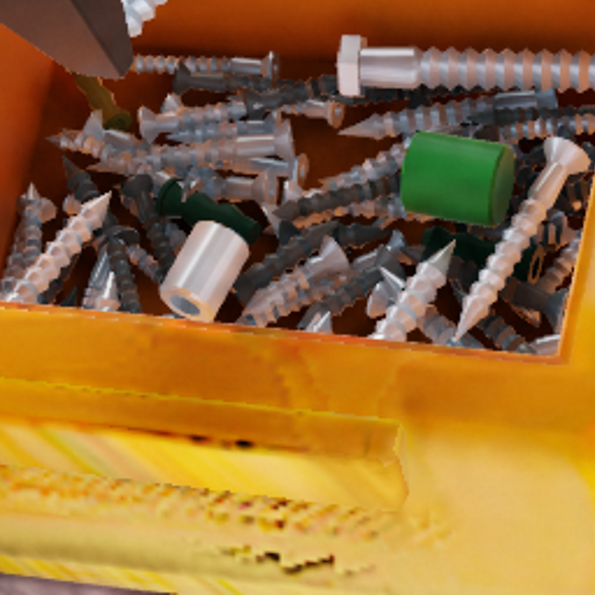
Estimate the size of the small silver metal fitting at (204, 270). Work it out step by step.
Actual size ~ 1.8 cm
Opposite edges: (180, 313), (229, 228)
Size in the image = sqrt((229 - 180)**2 + (313 - 228)**2) = 98 px
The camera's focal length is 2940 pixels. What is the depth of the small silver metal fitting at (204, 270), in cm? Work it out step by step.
Depth = focal length * actual size / size in the image = 2940 * 1.8 / 98 = 54.0 cm
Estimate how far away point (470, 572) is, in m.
0.457
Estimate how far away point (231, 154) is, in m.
0.544
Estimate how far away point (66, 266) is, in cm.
53.6
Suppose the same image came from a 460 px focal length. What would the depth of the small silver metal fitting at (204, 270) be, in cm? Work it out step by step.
Depth = focal length * actual size / size in the image = 460 * 1.8 / 98 = 8.4 cm
